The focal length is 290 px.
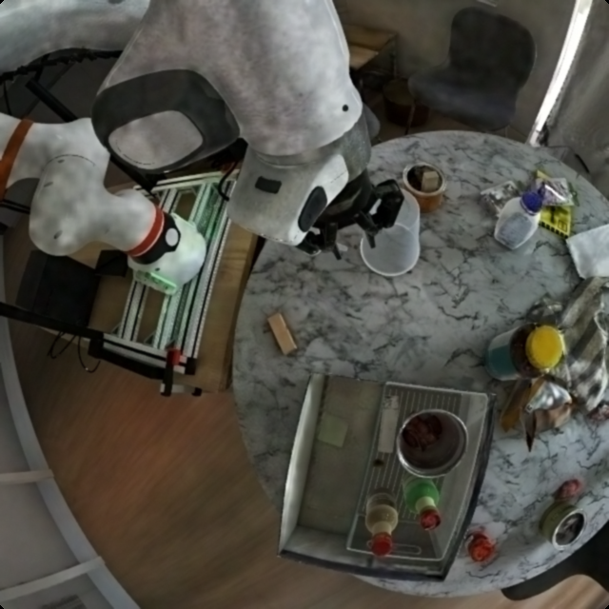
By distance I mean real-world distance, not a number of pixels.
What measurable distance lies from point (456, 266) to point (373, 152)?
325 millimetres

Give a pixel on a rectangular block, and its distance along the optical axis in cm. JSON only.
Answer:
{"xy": [289, 347], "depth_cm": 52.4}

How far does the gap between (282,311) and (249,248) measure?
18.8 centimetres

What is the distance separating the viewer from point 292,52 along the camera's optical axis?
10.3 cm

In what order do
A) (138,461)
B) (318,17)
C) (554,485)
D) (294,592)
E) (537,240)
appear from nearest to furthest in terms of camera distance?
(318,17) → (554,485) → (537,240) → (294,592) → (138,461)

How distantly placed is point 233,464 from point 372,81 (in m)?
2.437

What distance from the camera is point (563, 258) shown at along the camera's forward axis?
0.440 m

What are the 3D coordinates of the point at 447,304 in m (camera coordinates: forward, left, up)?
(0.487, -0.257, -0.001)

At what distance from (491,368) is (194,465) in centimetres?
141.9

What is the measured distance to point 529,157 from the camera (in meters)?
0.507

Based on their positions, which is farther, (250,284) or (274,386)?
(250,284)

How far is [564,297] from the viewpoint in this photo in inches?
16.68

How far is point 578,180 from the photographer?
1.508 feet

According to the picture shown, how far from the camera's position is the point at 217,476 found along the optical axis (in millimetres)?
1236

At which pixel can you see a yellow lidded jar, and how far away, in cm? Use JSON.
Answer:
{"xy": [505, 348], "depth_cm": 35.2}

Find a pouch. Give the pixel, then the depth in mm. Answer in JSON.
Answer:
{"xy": [554, 191], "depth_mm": 437}

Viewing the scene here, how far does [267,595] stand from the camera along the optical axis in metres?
0.994

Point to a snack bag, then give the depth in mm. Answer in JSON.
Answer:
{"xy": [549, 410], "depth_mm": 357}

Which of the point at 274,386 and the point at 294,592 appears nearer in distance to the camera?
the point at 274,386

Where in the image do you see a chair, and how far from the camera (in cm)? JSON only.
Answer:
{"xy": [460, 88], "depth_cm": 95.6}

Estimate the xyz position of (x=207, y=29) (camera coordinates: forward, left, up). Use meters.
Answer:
(0.086, 0.043, 0.123)

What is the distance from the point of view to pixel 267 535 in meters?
1.100
